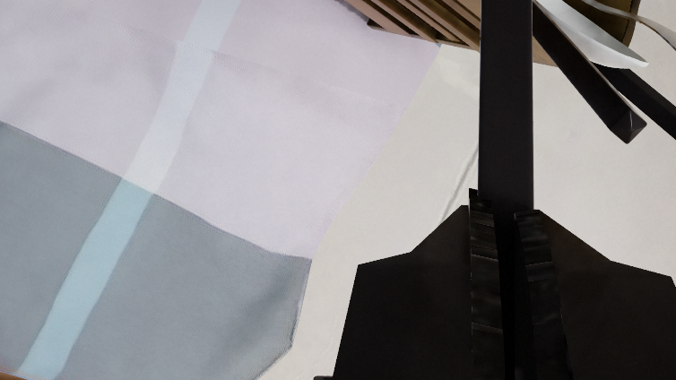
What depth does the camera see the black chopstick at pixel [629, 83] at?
13.7 inches
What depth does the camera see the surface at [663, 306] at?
3.6 inches
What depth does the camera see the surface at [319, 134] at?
18.4 inches
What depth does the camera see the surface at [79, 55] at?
15.3 inches
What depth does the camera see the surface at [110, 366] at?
16.4 inches
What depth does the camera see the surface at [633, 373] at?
3.2 inches
